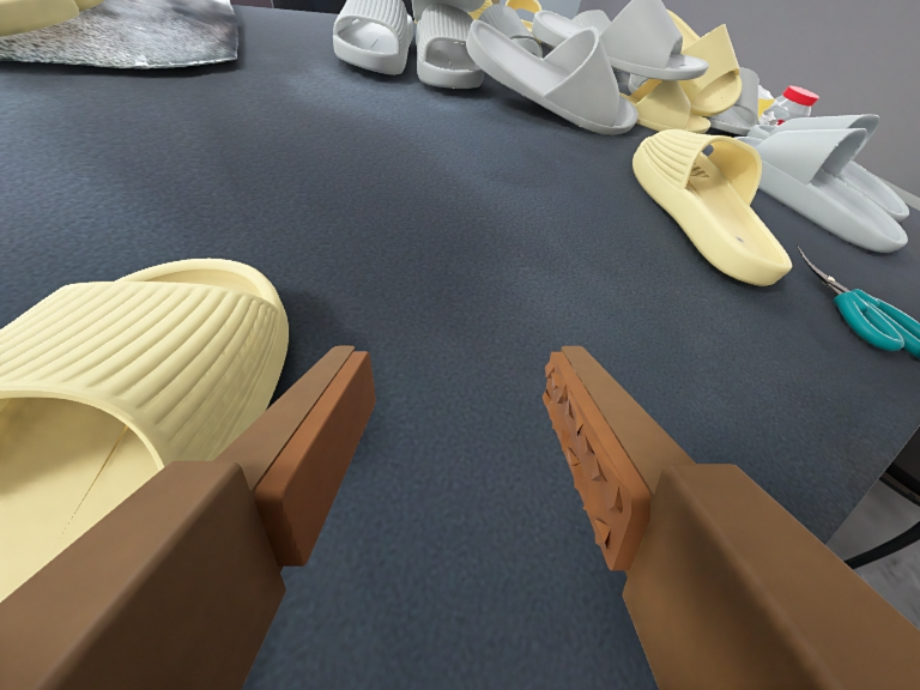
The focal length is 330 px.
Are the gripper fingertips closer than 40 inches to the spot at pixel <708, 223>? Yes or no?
yes
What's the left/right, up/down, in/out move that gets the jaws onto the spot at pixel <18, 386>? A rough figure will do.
left: 5 inches / down: 1 inch / forward: 1 inch
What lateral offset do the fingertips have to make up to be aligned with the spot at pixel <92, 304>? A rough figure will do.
left: 6 inches
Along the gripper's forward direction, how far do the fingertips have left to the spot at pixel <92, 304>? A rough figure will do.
3 inches
